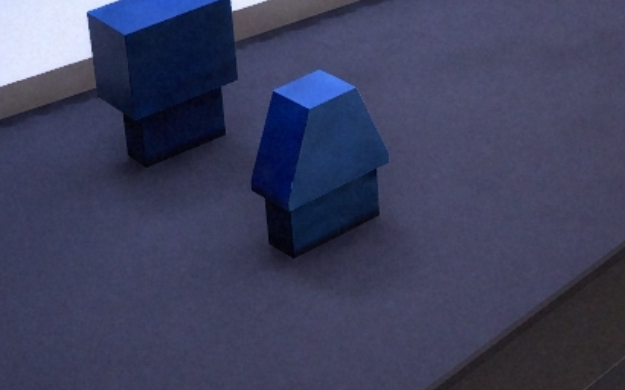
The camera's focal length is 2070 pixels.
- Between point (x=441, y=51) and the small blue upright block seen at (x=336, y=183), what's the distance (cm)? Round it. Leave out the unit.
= 7
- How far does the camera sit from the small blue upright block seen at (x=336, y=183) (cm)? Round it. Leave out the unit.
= 32
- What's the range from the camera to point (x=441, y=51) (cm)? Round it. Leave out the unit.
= 38
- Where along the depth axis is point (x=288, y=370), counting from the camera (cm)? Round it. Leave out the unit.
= 30
